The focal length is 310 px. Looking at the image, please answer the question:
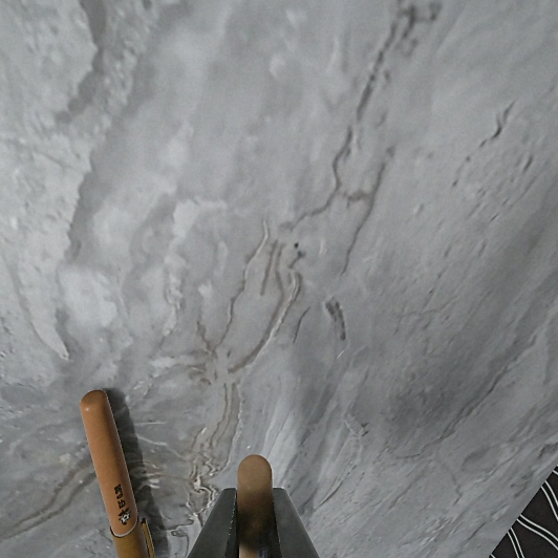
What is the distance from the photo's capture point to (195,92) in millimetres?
77

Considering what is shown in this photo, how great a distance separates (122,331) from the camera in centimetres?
10.6

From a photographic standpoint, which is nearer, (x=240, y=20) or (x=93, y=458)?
(x=240, y=20)

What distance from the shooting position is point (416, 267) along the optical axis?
127mm

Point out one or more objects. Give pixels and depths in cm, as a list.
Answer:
- orange pen (120,487): 13.0 cm

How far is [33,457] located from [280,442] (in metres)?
0.11

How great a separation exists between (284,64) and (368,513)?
0.871 ft

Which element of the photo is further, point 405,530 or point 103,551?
point 405,530

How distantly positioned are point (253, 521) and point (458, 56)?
14.4 centimetres

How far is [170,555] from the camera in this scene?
0.610 feet

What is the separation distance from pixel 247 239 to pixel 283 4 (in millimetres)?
64

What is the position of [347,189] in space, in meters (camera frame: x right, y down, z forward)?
(0.023, -0.031, 0.102)

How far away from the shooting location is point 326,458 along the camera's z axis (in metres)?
0.18

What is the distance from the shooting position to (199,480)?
15.9 cm

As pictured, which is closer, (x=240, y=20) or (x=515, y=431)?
(x=240, y=20)

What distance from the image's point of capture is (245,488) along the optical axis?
0.259 feet

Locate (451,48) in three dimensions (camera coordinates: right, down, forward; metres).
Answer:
(0.050, -0.068, 0.089)

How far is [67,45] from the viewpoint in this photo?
0.07 metres
